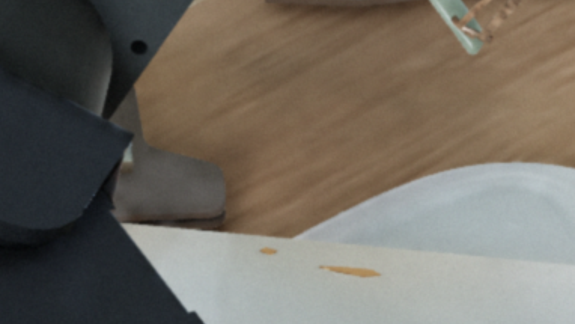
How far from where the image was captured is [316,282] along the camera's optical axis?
1.209m

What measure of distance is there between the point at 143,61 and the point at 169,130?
0.977 ft

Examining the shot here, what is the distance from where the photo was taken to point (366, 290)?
1.206 meters

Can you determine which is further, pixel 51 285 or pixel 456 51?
pixel 456 51

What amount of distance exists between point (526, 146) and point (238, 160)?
85mm

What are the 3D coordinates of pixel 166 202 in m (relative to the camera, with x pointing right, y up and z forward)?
(-0.035, -0.012, 1.267)

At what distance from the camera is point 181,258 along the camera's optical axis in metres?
1.218

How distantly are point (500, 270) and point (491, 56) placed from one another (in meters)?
0.147

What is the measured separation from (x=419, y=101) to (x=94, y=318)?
41.1cm

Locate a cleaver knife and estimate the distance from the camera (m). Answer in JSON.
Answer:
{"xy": [312, 282], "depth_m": 1.209}

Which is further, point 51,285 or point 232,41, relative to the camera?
point 232,41

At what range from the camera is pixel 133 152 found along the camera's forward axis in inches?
50.31

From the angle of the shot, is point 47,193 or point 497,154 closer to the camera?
point 47,193

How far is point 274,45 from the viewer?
1.351 meters

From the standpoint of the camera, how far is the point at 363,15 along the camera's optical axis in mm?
1366

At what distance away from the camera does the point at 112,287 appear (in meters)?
0.936

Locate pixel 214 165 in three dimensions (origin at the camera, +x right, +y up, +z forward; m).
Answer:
(-0.021, -0.001, 1.276)

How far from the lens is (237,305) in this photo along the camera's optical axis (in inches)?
47.27
